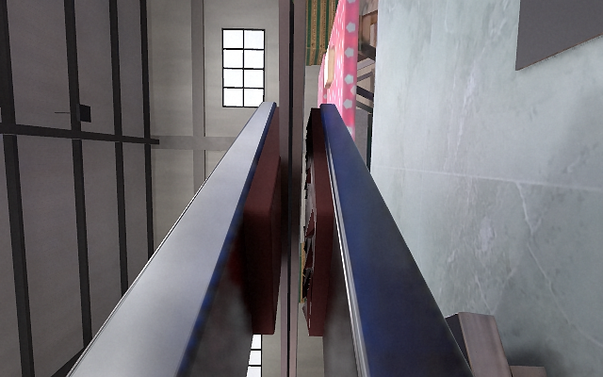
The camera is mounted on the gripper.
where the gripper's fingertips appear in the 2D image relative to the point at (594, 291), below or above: Above.
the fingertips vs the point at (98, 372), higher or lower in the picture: Higher.
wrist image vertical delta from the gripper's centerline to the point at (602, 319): Down 19.4 cm.
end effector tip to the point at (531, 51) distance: 39.2 cm.
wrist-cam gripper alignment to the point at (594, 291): Right 25.1 cm and down 18.0 cm.
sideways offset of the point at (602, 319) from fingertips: Right 25.0 cm.
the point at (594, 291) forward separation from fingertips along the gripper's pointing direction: 12.1 cm.
